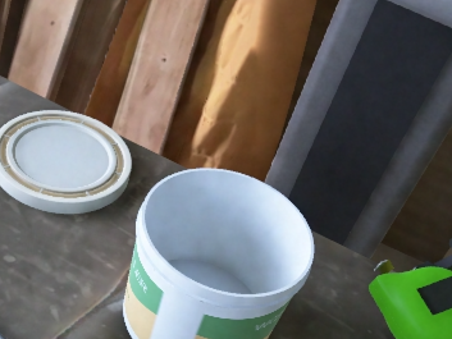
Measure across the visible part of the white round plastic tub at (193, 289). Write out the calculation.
Physical size ≈ 9.9 cm
Opposite edges: (137, 236), (284, 310)
Apparent size = √((284 − 137)² + (310 − 236)²) = 165 px
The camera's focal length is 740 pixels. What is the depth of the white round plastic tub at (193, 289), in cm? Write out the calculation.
Distance from the camera = focal length × physical size / apparent size = 740 × 9.9 / 165 = 44.4 cm
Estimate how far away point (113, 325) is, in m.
0.501
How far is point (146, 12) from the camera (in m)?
1.381
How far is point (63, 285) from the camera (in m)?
0.516
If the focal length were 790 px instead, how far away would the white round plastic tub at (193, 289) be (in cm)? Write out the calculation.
Distance from the camera = focal length × physical size / apparent size = 790 × 9.9 / 165 = 47.4 cm
